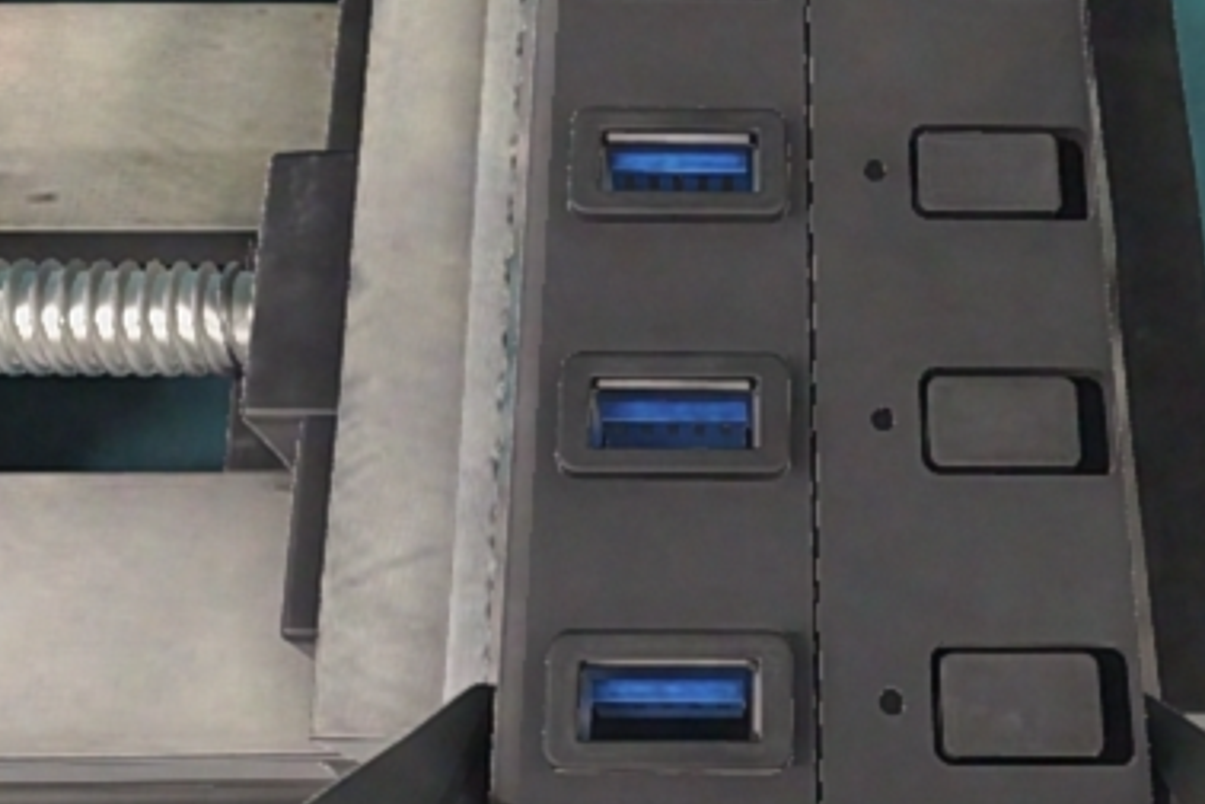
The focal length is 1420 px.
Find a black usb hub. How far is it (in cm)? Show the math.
Pixel: (824, 30)
Endpoints: (514, 389), (1114, 389)
Size in the image = 1114 - 514 = 600 px
True size: about 4.6 cm
Distance = focal length * true size / size in the image = 1420 * 4.6 / 600 = 10.9 cm
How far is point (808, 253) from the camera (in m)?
0.113
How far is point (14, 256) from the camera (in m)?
0.187
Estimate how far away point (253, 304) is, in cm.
15.6
